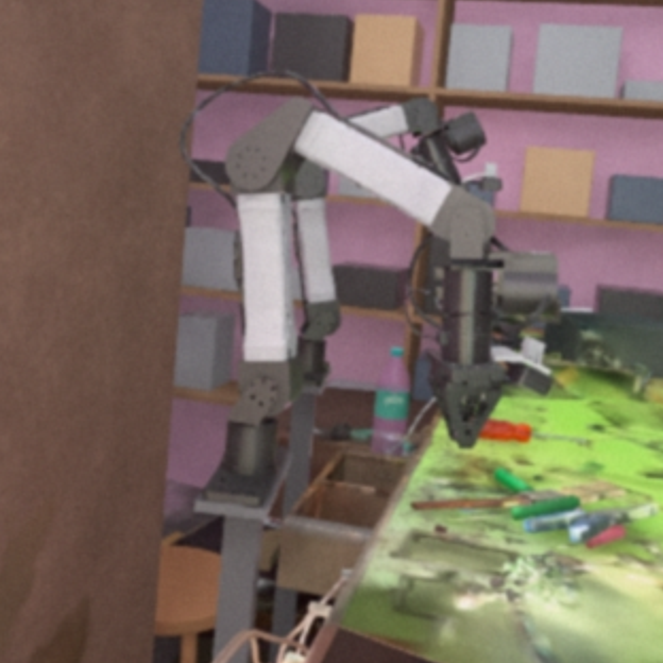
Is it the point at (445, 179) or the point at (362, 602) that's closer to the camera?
The point at (362, 602).
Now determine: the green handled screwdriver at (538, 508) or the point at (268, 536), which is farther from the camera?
The point at (268, 536).
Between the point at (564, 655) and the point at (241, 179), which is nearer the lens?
The point at (564, 655).
